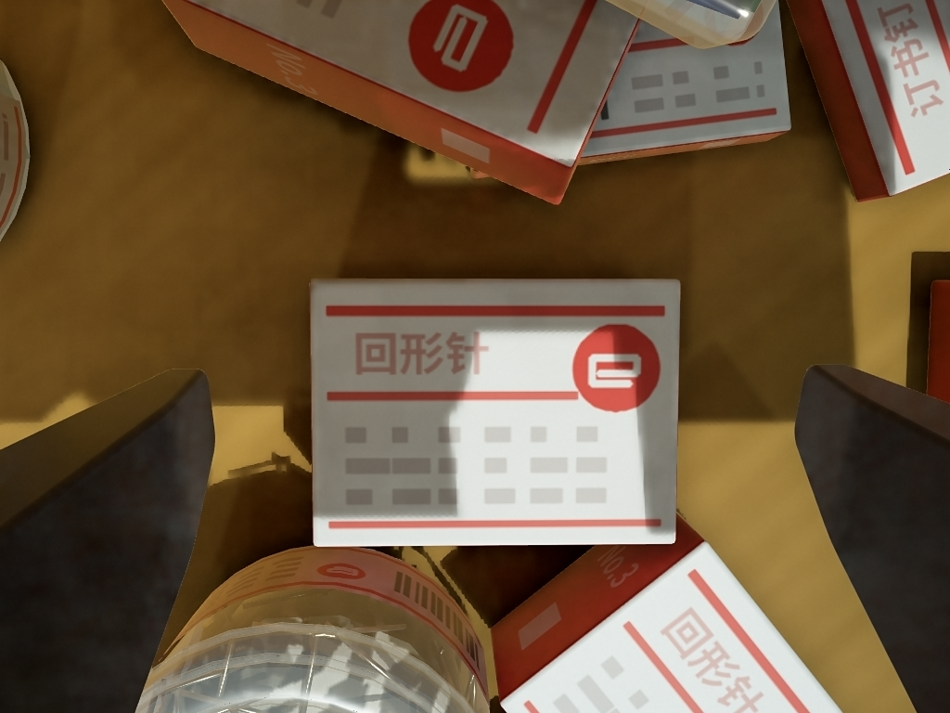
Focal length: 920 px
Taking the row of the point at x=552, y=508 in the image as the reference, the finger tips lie above it.
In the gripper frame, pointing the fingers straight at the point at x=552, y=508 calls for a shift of 1 centimetre right and 2 centimetres down.
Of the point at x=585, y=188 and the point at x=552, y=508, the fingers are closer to the point at x=552, y=508.
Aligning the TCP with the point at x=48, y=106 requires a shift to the left.
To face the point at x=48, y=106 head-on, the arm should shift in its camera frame up.
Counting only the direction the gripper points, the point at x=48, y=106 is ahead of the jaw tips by 6 centimetres.
